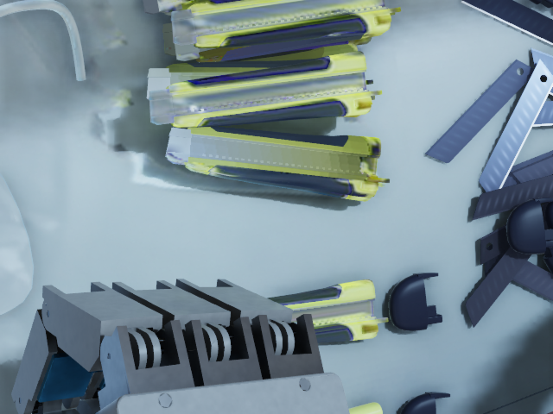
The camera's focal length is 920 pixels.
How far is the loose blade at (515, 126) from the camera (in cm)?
65.2
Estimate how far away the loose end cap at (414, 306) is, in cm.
61.9
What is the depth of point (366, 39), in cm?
59.2
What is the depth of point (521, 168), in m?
0.641
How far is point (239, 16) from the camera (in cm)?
53.7
